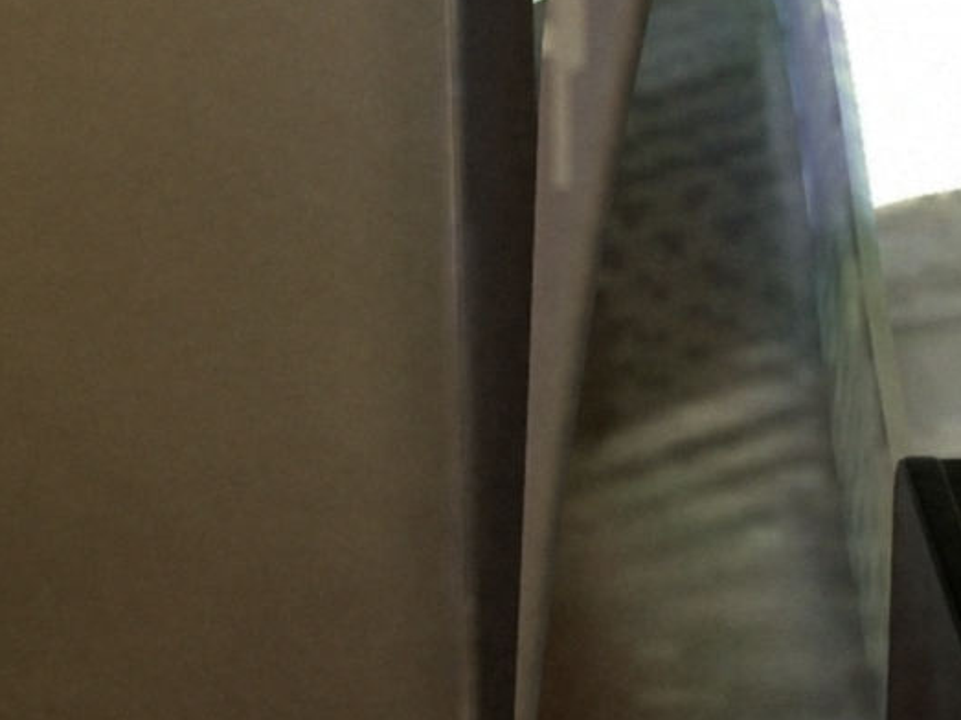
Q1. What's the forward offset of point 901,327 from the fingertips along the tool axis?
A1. ~18.5 cm

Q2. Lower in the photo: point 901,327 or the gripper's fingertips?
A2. The gripper's fingertips

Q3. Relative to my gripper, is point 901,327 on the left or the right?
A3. Right

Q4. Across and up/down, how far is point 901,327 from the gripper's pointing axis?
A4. Right by 5.4 cm, then down by 5.0 cm

